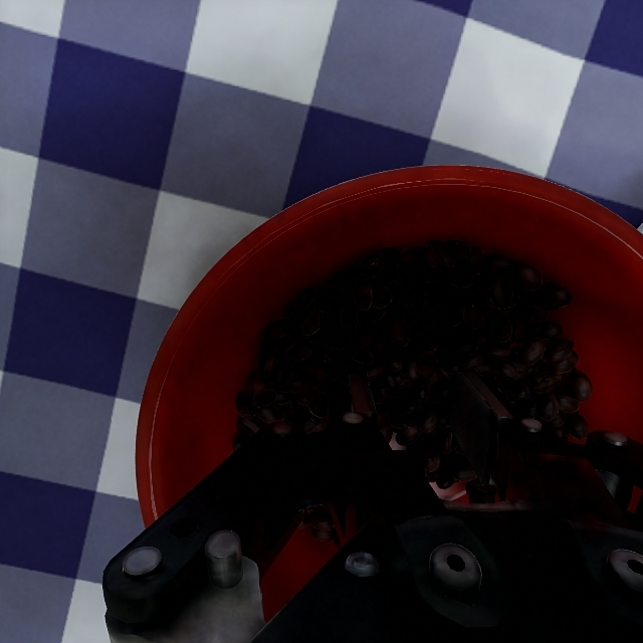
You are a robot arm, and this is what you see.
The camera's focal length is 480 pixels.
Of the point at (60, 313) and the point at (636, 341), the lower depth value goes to the point at (636, 341).
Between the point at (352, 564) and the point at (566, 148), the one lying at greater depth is the point at (566, 148).
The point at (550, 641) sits 6.6 cm from the camera.
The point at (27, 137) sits 16.5 cm from the camera.
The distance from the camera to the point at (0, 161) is 16.6 cm.
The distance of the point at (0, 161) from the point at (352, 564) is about 17.5 cm.
